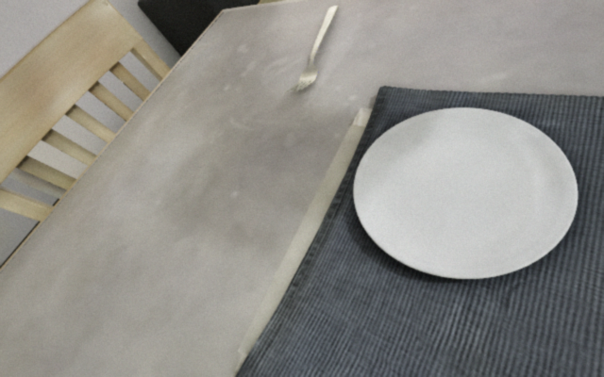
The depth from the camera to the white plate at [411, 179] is 21.7 cm.
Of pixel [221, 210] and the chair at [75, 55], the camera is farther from the chair at [75, 55].
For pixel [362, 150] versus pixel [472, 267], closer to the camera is pixel [472, 267].
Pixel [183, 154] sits 38.4 cm from the camera.
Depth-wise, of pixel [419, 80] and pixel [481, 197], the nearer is pixel [481, 197].
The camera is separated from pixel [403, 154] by 23.2 cm.
